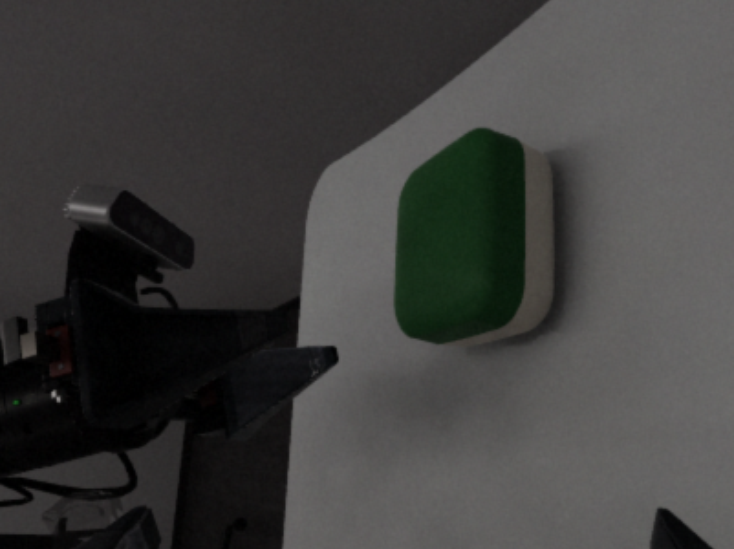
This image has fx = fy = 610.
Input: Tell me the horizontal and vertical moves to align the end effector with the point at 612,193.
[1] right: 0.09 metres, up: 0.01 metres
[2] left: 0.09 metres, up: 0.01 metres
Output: 1
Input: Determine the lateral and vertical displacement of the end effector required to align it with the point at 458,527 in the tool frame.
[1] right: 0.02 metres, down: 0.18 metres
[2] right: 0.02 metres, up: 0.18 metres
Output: 1
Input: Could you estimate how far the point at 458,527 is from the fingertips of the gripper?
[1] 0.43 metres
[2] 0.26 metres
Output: 2
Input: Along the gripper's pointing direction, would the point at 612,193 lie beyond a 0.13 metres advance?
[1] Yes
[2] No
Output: 1
